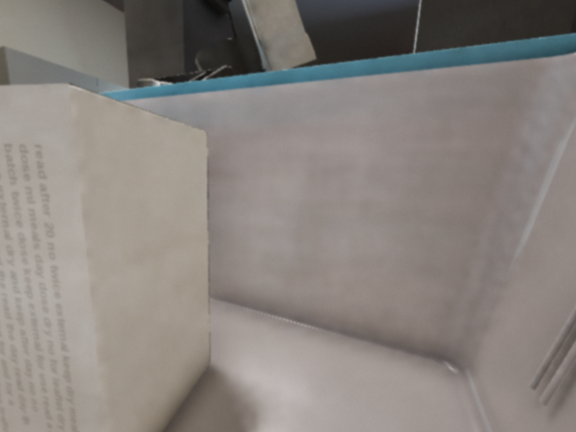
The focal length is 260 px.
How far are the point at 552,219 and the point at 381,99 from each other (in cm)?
6.0

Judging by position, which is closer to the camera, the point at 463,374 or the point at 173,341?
the point at 173,341

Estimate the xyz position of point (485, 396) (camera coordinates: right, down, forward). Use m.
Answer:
(0.054, 0.049, 0.070)

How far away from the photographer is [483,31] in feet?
0.961

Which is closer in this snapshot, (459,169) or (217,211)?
(459,169)

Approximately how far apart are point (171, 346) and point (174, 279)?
0.017 m

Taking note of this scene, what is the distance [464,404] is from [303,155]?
0.095m

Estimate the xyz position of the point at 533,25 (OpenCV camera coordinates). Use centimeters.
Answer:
(25.4, -19.7, 27.8)

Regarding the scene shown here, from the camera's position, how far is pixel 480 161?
0.083 metres

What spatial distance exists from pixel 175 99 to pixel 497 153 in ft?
0.439

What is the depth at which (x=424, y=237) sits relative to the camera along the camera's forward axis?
0.090 m

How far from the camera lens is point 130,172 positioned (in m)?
0.046

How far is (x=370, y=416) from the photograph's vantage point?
0.221ft

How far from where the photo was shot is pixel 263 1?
0.294 metres

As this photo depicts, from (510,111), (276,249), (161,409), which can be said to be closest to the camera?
(161,409)

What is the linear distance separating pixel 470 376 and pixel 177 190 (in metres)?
0.102

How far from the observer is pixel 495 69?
80mm

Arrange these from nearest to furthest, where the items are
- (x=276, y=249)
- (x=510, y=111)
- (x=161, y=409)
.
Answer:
(x=161, y=409) → (x=510, y=111) → (x=276, y=249)

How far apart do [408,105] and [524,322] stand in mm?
71

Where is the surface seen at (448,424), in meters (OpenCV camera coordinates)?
(0.042, 0.055, 0.066)

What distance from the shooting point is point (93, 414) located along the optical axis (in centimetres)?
4.3

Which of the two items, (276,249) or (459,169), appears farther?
(276,249)

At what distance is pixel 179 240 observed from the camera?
0.062 metres
